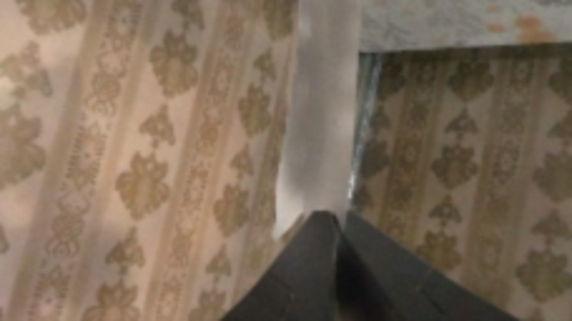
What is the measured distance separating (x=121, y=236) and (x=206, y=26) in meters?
0.253

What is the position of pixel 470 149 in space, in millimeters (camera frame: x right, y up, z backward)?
(275, 14, -698)

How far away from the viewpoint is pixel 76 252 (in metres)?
0.444

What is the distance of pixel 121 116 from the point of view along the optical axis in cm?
47.5

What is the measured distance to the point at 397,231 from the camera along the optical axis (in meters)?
0.725

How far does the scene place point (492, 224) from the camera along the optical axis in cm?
65.2

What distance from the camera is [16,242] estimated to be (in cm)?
40.1

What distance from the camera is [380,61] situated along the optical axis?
0.824 m

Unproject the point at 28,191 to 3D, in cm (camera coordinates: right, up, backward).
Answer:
(-21.5, -2.9, -40.8)

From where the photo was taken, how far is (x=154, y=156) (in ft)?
1.672

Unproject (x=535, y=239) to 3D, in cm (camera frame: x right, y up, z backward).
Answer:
(33.5, -10.8, -61.7)

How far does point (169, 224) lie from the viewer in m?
0.531

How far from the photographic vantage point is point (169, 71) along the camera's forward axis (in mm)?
519

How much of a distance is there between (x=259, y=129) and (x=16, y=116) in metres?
0.309
